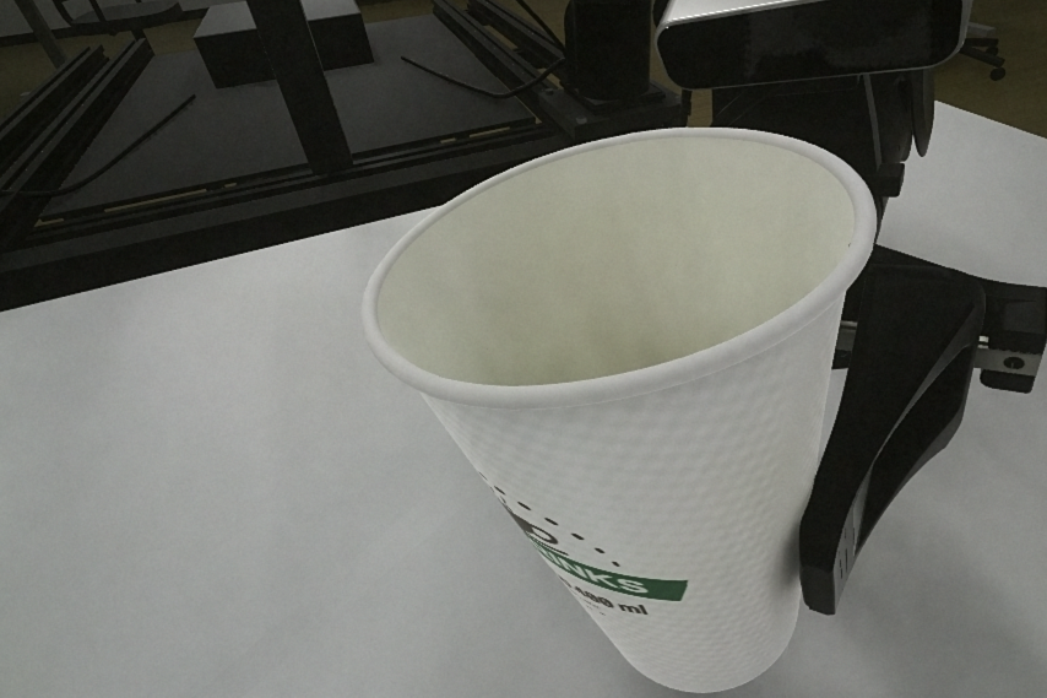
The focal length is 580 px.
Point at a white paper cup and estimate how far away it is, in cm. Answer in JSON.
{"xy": [658, 427], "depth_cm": 7.4}
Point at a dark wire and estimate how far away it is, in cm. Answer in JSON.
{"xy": [441, 76], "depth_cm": 80.8}
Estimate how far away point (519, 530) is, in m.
0.268
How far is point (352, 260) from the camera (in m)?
0.459
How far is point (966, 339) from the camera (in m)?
0.132
